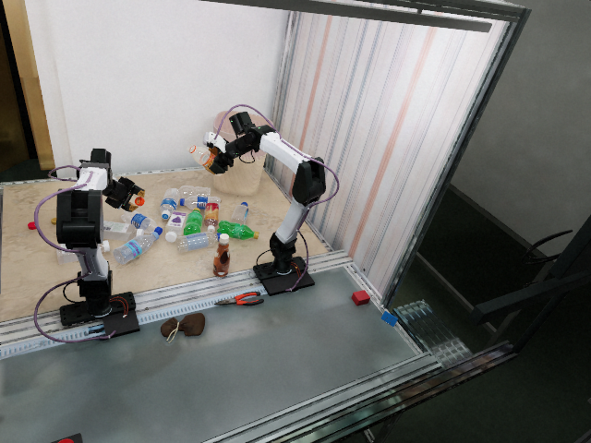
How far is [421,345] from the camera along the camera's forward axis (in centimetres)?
137.5

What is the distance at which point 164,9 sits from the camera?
1.59 meters

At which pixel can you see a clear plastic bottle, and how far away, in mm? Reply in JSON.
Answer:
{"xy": [198, 153], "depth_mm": 1405}

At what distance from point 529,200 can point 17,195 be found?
2.29 metres

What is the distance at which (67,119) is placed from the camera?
1678 millimetres

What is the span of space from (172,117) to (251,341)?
1118 mm

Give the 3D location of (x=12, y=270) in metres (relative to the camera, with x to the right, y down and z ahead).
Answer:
(-0.891, 0.155, 1.296)

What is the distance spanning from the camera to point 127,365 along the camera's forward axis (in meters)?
1.12

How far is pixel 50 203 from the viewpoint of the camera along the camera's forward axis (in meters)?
1.58

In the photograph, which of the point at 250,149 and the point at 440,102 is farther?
the point at 250,149

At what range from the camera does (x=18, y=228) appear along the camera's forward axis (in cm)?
144.8

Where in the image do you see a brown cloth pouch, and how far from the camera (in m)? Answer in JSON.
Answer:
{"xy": [197, 324], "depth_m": 1.246}

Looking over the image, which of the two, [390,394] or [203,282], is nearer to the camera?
[390,394]

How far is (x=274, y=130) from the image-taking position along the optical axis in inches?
52.56

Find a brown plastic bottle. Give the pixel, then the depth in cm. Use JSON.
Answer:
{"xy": [220, 260], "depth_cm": 139.3}

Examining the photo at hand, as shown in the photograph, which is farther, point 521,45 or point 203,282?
point 521,45

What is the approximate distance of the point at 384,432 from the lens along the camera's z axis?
157.7cm

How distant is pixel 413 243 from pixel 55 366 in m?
1.07

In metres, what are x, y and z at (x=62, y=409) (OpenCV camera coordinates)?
(-0.563, 0.454, 0.994)

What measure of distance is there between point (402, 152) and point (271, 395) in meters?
0.84
